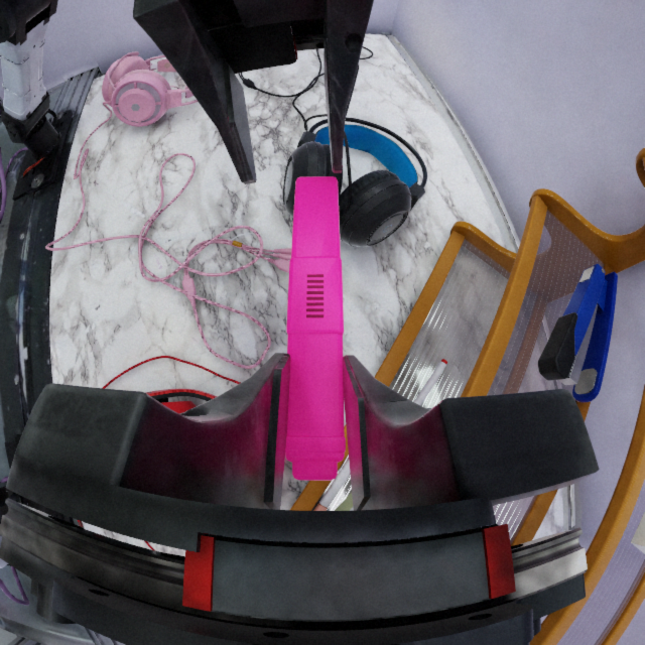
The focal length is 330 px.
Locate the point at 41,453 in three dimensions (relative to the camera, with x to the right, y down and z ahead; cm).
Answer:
(-3.5, 1.6, 2.8)

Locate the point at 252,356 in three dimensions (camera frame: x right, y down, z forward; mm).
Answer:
(-83, 40, 378)

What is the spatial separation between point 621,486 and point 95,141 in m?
0.763

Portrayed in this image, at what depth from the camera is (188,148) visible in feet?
1.426

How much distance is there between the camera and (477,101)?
1.485ft

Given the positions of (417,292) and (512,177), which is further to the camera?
(512,177)

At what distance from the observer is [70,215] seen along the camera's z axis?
39.2 cm

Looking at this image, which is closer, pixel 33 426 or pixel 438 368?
pixel 33 426

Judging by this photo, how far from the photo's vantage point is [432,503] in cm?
3.4

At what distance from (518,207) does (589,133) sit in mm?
196

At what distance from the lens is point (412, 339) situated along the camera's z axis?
1.238 ft

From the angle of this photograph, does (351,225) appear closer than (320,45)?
No

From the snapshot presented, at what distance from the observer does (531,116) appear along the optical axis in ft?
1.154

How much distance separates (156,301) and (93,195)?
23.7 cm

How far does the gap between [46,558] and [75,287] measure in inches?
18.80

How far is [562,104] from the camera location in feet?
0.940

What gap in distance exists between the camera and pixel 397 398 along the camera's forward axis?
0.088m
